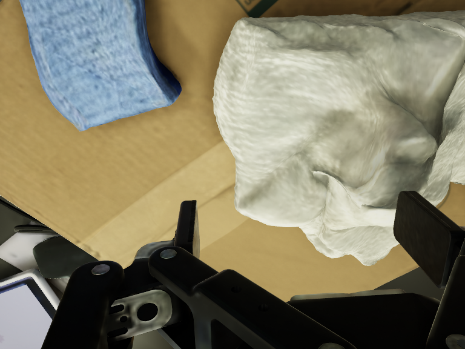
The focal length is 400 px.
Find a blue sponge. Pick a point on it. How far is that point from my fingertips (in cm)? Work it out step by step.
Where the fingertips would meet: pixel (293, 203), depth ≈ 17.5 cm
Blue sponge: pixel (82, 58), depth ≈ 21.2 cm
Ahead = object depth − fingertip depth = 21.2 − 17.5 = 3.7 cm
Right of the fingertips ≈ -10.7 cm
Down from the fingertips ≈ -7.5 cm
Total distance = √(ahead² + right² + down²) = √(3.7² + (-10.7)² + (-7.5)²) = 13.6 cm
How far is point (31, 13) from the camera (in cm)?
19.7
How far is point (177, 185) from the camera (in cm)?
28.9
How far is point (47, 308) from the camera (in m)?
0.689
